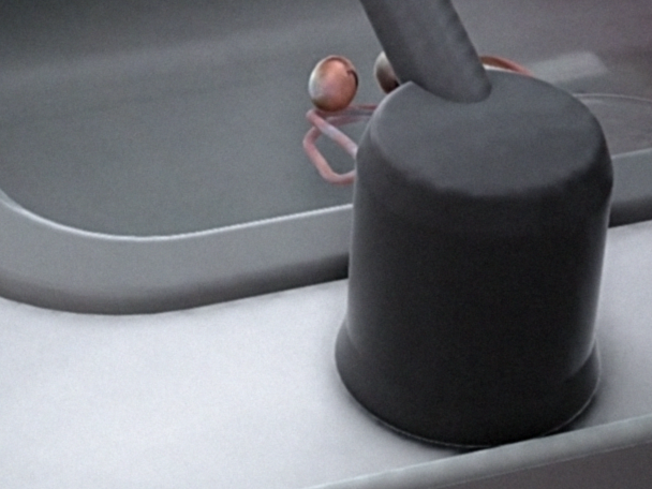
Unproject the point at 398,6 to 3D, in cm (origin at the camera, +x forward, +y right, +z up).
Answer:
(43.5, 1.0, 3.4)

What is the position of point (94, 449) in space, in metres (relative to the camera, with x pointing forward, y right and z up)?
(0.427, -0.032, -0.029)

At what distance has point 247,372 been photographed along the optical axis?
443 mm

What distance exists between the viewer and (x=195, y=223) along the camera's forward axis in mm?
579

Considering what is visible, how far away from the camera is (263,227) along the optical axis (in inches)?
18.36

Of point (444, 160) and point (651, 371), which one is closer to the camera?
point (444, 160)

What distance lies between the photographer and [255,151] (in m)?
0.600

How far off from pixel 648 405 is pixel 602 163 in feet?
0.138

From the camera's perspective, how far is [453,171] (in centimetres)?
41.2

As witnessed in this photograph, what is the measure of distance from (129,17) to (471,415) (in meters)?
0.212

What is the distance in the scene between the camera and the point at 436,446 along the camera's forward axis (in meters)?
0.431

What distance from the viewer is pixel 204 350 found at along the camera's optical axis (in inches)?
17.58

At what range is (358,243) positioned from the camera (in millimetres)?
426

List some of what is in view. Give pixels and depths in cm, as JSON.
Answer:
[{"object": "tap knob", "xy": [488, 258], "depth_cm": 41.2}]
